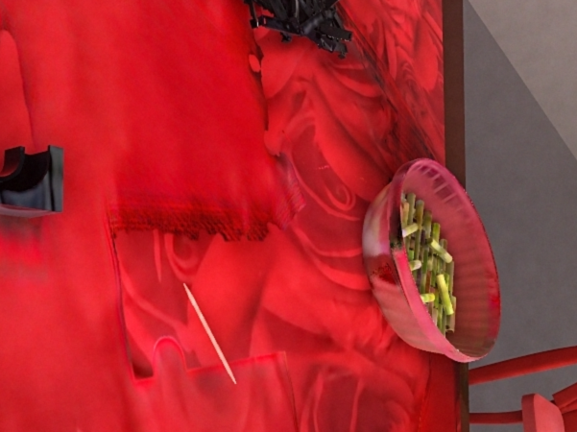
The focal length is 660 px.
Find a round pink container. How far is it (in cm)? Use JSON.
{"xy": [479, 273], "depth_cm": 63.1}
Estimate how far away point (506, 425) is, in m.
1.994
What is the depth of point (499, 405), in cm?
199.4
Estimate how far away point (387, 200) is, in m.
0.521
